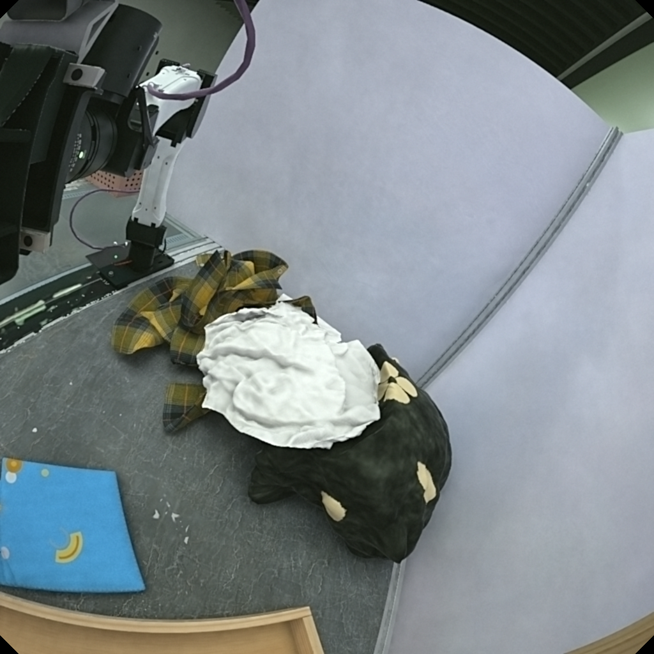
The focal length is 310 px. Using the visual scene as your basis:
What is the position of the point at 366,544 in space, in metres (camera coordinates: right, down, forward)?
(0.054, 0.297, 0.348)

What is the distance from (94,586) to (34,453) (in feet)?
0.61

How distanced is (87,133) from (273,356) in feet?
1.27

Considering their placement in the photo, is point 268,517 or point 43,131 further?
point 268,517

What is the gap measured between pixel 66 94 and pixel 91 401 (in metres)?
0.42

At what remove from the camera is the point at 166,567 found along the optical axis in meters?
0.25

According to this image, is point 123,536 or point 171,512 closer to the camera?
point 123,536

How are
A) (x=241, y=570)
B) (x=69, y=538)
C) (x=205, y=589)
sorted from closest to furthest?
(x=69, y=538), (x=205, y=589), (x=241, y=570)

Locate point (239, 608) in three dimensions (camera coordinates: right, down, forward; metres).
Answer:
(-0.106, 0.340, 0.254)

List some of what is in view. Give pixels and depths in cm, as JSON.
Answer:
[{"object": "blue folded cloth", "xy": [53, 531], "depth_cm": 19.2}, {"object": "white crumpled cloth", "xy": [295, 359], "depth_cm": 46.7}]

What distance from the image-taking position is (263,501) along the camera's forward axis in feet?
1.25

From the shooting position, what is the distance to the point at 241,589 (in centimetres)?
27.7

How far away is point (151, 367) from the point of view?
0.47m

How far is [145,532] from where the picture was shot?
27.4 cm

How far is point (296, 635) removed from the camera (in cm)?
23.6

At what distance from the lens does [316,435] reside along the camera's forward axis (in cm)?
35.9

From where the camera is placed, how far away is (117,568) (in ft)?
0.69

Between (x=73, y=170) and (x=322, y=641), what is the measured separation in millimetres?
534
